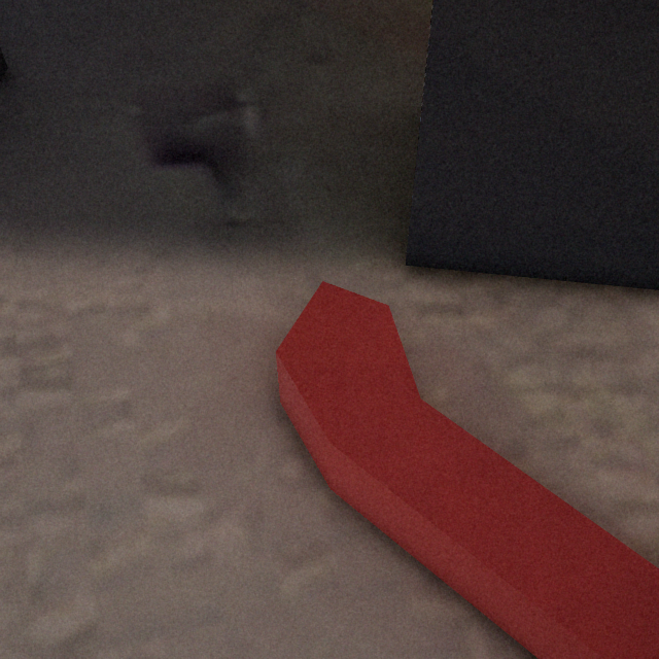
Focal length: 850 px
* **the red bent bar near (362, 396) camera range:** 368 mm
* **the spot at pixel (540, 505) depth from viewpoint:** 338 mm
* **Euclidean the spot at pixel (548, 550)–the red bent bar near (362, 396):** 99 mm
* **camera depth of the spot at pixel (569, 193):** 409 mm
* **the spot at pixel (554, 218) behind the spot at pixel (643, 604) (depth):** 110 mm
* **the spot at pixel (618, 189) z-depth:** 404 mm
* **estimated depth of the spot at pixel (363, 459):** 350 mm
